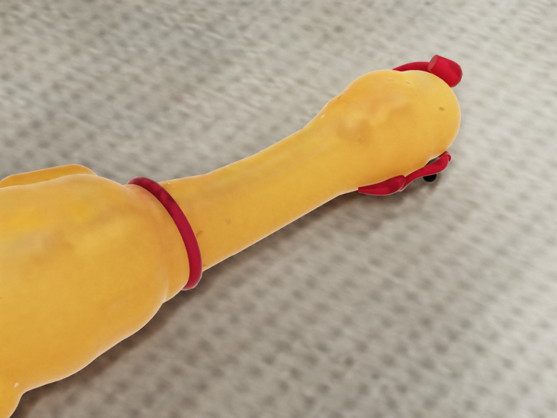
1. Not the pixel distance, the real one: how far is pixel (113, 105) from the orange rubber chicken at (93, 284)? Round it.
0.15 metres
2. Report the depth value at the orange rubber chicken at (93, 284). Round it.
0.50 metres
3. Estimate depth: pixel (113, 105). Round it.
0.64 metres
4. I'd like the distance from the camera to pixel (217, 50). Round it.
0.66 metres
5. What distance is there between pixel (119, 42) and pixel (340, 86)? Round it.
0.11 metres
